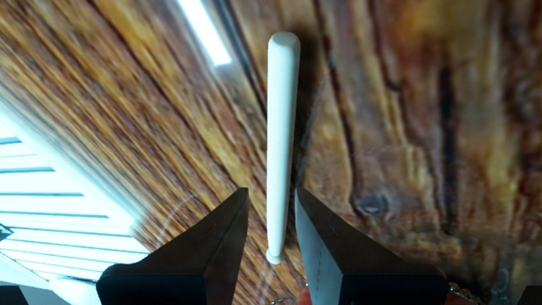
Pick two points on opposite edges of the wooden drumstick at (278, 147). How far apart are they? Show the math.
Actual span ~ 1.4 cm
Edge pixels: (267, 147), (292, 148)
Span in pixels = sqrt((292 - 267)**2 + (148 - 147)**2) = 25 px
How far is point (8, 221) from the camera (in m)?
0.53
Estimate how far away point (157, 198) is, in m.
0.34
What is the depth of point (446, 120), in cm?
18.7
